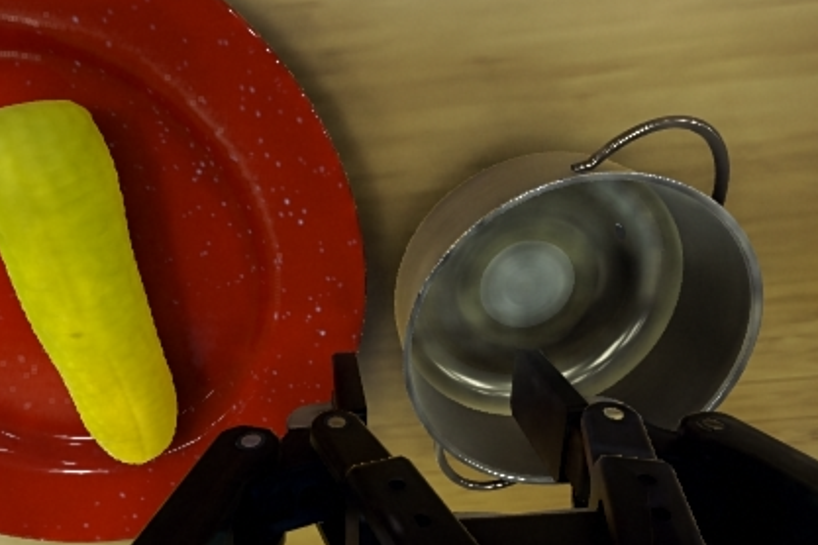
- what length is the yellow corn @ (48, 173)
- 140 millimetres.
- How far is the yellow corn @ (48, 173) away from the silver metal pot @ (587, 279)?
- 209 millimetres.
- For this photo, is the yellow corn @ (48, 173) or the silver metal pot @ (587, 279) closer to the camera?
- The yellow corn.
